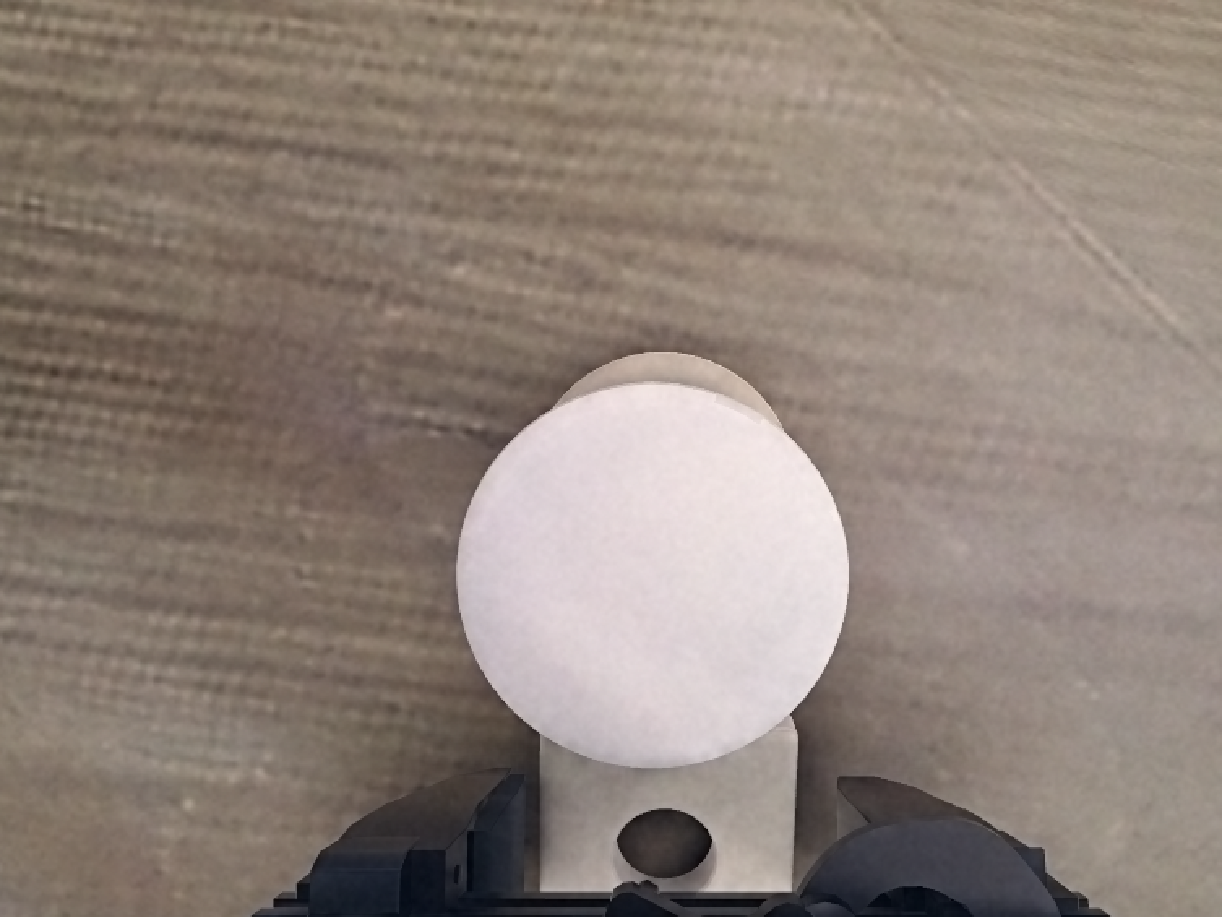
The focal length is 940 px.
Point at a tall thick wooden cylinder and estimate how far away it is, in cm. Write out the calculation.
Pixel: (708, 557)
Edges: (456, 574), (848, 574)
Size in pixels = 848 - 456 = 392 px
True size: about 2.9 cm
Depth = focal length * true size / size in pixels = 940 * 2.9 / 392 = 7.0 cm
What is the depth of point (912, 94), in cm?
15.1
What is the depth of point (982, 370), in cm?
15.8
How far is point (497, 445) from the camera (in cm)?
15.9
